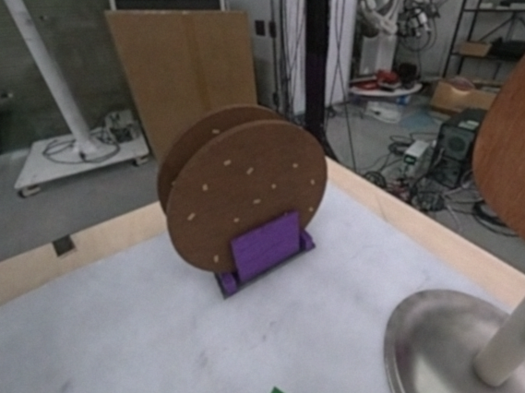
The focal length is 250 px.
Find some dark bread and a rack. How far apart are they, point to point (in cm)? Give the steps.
Dark bread: pixel (251, 197), depth ≈ 24.1 cm
Rack: pixel (268, 245), depth ≈ 27.4 cm
Gap across the image ≈ 5.8 cm
Depth gap = 27.4 − 24.1 = 3.3 cm
Distance = √(gap across the image² + depth gap²) = √(5.8² + 3.3²) = 6.7 cm
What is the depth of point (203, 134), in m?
0.242
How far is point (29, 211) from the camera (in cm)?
134.6
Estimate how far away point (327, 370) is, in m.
0.214
